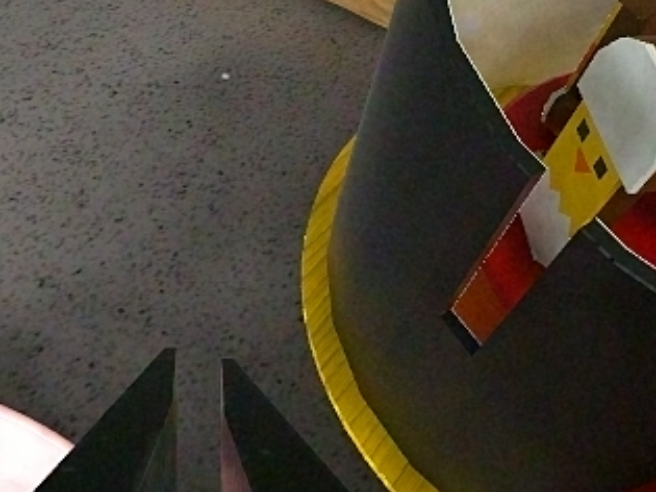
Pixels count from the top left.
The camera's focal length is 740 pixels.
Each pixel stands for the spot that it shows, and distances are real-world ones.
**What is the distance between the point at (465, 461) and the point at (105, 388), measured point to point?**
Around 4.9 inches, point to point.

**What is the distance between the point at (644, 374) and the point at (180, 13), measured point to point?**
Around 10.7 inches, point to point.

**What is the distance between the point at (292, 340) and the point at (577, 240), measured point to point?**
Around 6.3 inches, point to point.

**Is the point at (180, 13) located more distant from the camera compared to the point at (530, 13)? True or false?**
True.

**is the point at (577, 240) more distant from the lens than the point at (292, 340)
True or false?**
False.

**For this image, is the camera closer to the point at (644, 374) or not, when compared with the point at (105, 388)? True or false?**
True.

